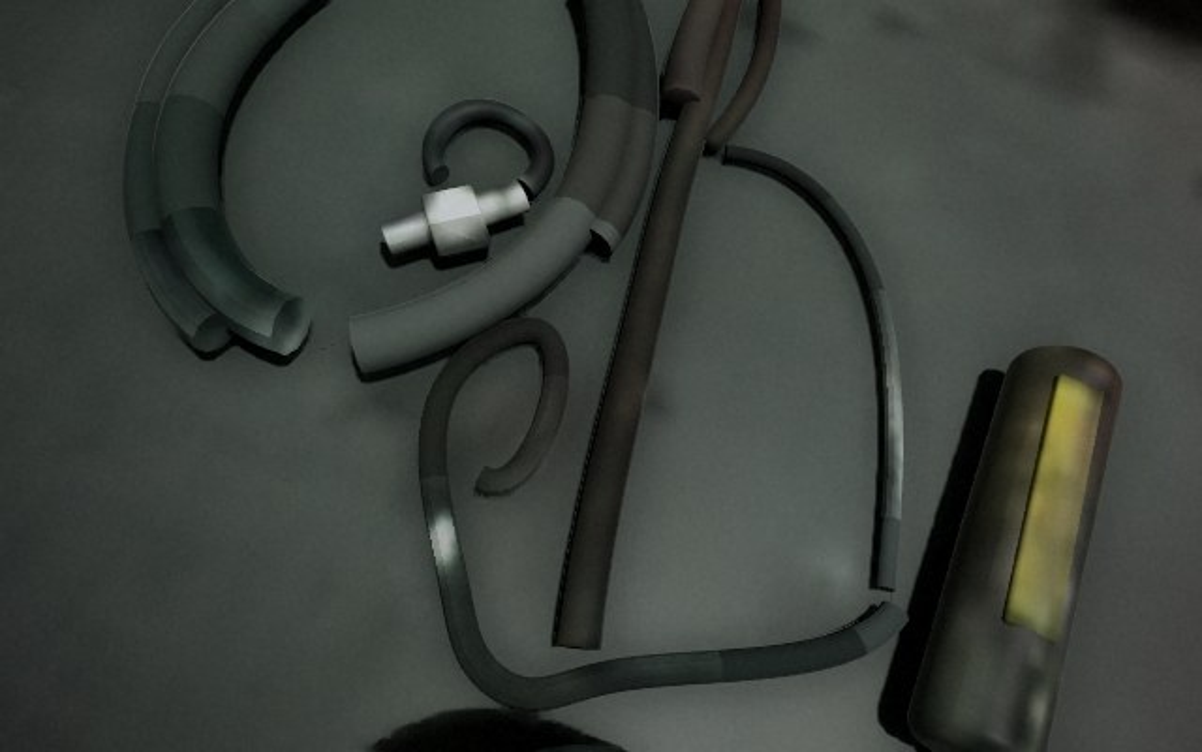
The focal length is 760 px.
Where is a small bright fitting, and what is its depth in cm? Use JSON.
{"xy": [462, 211], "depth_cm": 17.3}
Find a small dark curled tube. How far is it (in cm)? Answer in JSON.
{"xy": [442, 128], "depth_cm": 19.3}
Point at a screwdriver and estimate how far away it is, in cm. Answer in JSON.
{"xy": [1020, 474], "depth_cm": 15.2}
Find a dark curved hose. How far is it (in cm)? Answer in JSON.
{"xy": [171, 91], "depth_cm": 18.2}
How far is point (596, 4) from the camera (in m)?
0.205
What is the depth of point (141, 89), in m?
0.185
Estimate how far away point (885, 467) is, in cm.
16.8
